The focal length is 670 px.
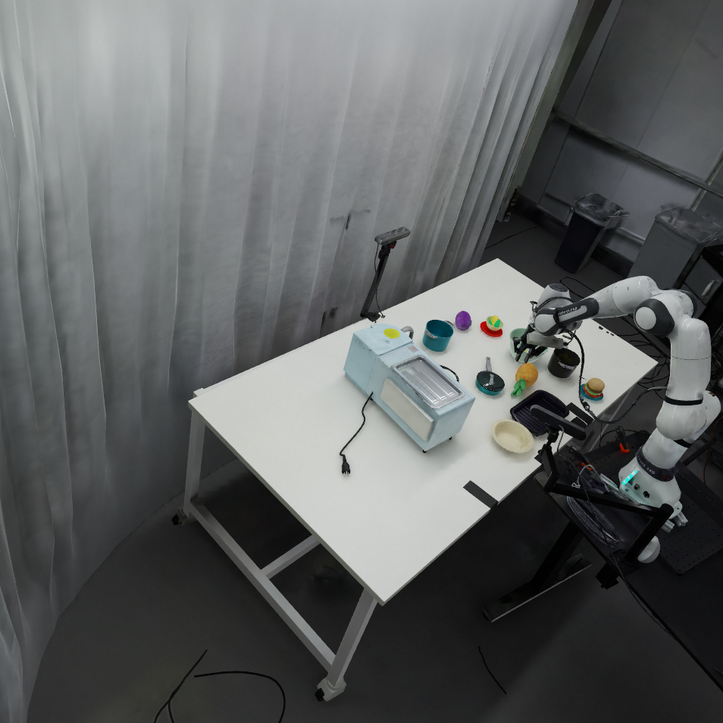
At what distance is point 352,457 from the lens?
2.208m

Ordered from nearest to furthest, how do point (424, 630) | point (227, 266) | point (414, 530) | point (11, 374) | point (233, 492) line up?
point (11, 374) < point (414, 530) < point (227, 266) < point (424, 630) < point (233, 492)

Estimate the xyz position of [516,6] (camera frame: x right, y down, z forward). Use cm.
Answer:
(60.1, -137.7, 260.7)

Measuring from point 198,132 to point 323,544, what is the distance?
1.213 m

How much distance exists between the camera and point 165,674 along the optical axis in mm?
2336

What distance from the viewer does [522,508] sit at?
10.628 feet

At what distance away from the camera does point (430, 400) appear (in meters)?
2.184

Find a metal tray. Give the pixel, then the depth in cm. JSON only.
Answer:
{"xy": [433, 380], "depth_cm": 227.5}

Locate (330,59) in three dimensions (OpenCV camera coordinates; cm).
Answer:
(-9.6, -92.4, 206.3)

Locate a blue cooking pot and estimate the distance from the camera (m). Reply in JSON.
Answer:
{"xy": [441, 330], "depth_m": 2.771}

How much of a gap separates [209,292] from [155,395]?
1.365 feet

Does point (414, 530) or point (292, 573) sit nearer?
point (414, 530)

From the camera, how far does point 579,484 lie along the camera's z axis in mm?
2278

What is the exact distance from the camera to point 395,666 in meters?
2.527

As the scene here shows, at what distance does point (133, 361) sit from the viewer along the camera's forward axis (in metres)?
2.117

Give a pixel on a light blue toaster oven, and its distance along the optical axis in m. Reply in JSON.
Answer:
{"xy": [373, 341], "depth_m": 2.344}

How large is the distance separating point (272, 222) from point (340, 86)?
49.3 cm

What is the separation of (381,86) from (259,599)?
1.940 m

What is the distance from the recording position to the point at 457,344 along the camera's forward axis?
109.84 inches

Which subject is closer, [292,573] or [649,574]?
[649,574]
